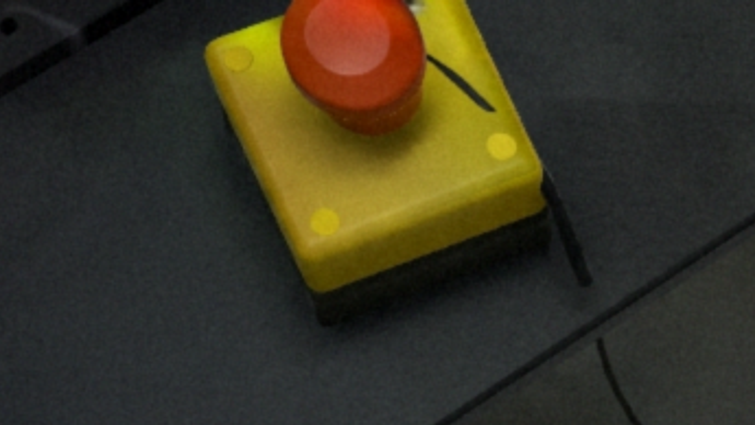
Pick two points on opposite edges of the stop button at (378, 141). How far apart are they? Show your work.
Actual size: about 7.5 cm
Endpoints: (260, 197), (503, 84)
Size in pixels = sqrt((503 - 260)^2 + (197 - 84)^2) = 268 px
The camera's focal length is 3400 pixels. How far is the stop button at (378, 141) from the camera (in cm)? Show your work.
Depth = focal length * actual size / size in pixels = 3400 * 7.5 / 268 = 95.1 cm
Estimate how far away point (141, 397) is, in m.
0.968
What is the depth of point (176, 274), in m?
0.983
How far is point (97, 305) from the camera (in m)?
0.979
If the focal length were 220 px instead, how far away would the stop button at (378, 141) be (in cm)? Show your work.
Depth = focal length * actual size / size in pixels = 220 * 7.5 / 268 = 6.2 cm
